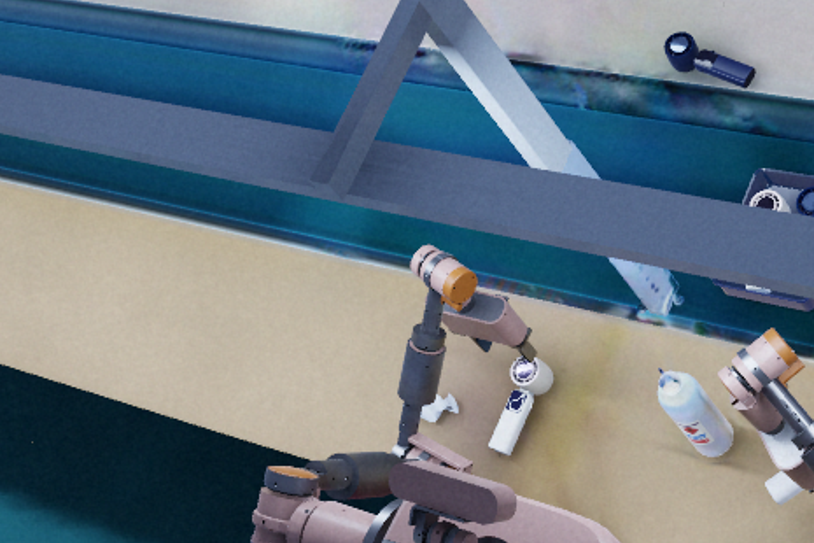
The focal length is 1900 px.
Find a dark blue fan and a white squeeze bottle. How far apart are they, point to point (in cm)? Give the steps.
Dark blue fan: pixel (734, 72), depth ≈ 322.8 cm
White squeeze bottle: pixel (715, 442), depth ≈ 285.6 cm
Difference in the image plane ≈ 57.8 cm
Depth difference = 322.8 - 285.6 = 37.2 cm
Straight-line distance = √(difference in the image plane² + depth difference²) = √(57.8² + 37.2²) = 68.7 cm
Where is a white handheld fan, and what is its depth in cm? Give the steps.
Location: (527, 377)
Opposite edges: (494, 449), (539, 359)
Span in the image = √((539 - 494)² + (449 - 359)²) = 101 px
True span ≈ 16.2 cm
Distance from the camera = focal length · true span / span in the image = 1900 · 16.2 / 101 = 304.8 cm
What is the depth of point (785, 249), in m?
2.02
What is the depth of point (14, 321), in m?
3.77
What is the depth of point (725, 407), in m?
2.93
